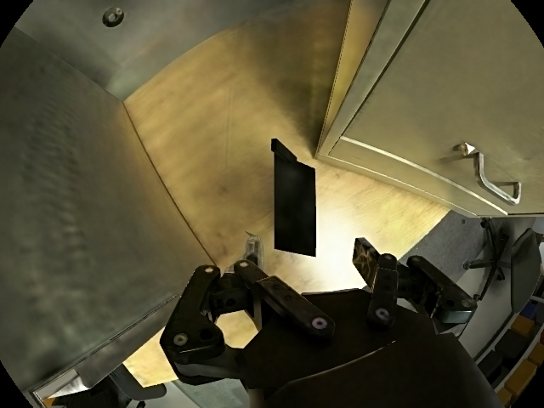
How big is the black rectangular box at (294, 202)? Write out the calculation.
Physical size ≈ 10.3 cm
Edges: (293, 153), (296, 253)
Apparent size = √((296 - 293)² + (253 - 153)²) = 100 px
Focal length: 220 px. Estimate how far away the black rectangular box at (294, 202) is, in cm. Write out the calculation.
Depth = focal length × physical size / apparent size = 220 × 10.3 / 100 = 22.7 cm
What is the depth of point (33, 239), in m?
0.084
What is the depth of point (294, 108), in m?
0.376
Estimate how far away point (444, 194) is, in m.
0.284
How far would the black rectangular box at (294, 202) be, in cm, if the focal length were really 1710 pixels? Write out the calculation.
Depth = focal length × physical size / apparent size = 1710 × 10.3 / 100 = 176.1 cm
